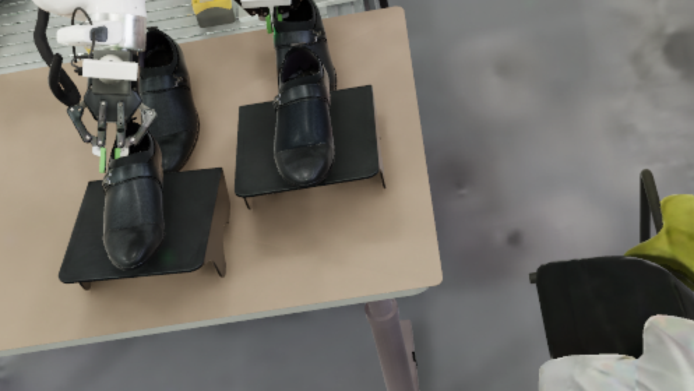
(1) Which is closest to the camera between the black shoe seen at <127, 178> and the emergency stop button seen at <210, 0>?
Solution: The black shoe
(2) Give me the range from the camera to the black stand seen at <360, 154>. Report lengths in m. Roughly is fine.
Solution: Around 2.1m
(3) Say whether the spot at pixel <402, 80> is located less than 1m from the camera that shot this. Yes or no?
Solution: No
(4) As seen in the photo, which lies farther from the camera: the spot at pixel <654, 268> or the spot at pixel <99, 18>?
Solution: The spot at pixel <654, 268>
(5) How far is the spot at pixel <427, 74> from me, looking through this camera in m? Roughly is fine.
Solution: Around 3.5m
